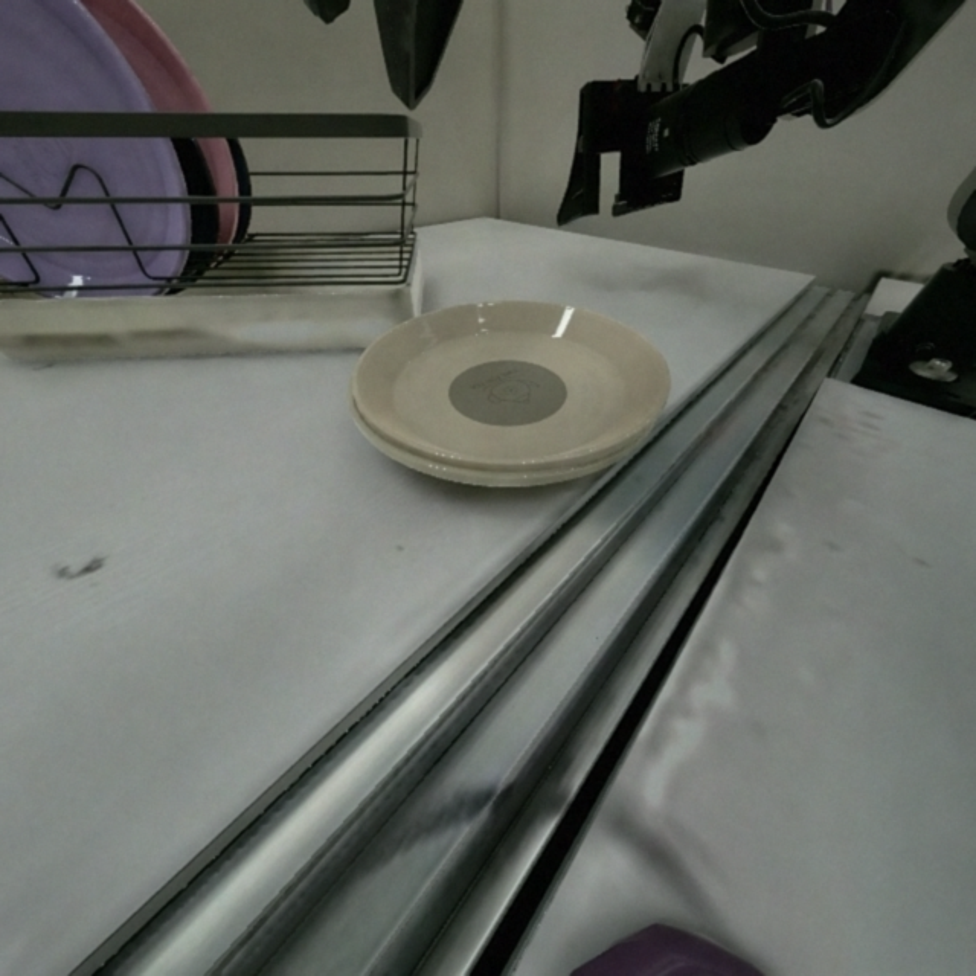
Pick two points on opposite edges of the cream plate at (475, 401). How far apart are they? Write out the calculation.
True size ~ 19.1 cm
Opposite edges: (352, 386), (670, 386)
Apparent size = 670 - 352 = 318 px
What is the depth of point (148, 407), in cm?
24.7
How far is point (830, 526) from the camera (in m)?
0.17
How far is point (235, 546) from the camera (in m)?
0.17
